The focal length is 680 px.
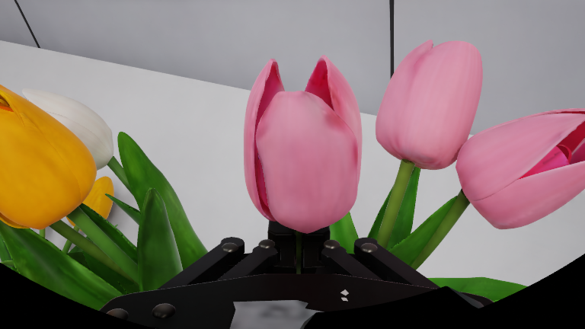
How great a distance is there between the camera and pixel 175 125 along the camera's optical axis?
65.0cm

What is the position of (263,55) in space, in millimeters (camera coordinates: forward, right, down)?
(646, -27, -104)

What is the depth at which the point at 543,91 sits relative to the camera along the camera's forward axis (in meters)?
0.553

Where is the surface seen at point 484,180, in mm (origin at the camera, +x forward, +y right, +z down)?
(204, 58, 5)

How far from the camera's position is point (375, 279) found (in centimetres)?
16.2

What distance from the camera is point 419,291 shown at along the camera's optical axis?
0.157 m

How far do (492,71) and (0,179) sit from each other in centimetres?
44.7

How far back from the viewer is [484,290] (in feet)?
0.791

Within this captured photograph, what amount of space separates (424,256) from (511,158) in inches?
2.26

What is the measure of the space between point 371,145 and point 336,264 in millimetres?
433

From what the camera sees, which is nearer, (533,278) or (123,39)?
(533,278)

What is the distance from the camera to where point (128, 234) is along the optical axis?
0.570m

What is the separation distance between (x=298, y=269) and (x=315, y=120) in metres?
0.069

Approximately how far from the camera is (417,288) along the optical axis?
0.159 m

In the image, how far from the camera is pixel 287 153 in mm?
156

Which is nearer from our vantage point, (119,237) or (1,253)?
(119,237)

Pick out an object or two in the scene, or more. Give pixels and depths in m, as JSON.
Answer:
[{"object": "orange-yellow tulip", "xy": [38, 145], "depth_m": 0.202}]

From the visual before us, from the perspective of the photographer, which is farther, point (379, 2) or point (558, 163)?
point (379, 2)
